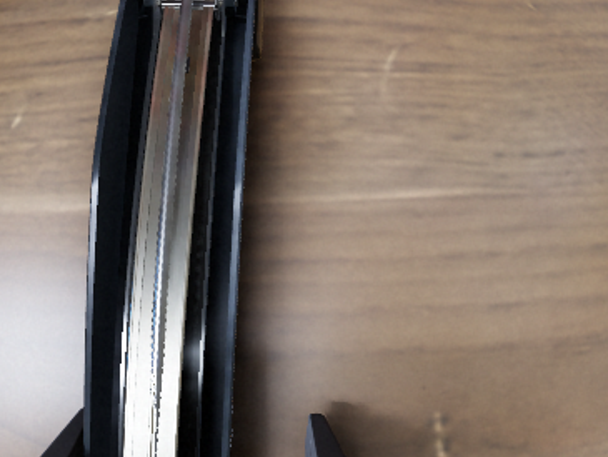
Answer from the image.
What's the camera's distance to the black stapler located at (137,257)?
101 millimeters.
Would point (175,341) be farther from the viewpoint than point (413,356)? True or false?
False.
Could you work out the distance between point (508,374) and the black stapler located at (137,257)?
103 millimeters.
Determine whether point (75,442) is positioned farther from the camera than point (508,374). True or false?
False.
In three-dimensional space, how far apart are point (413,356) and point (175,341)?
65 millimeters.
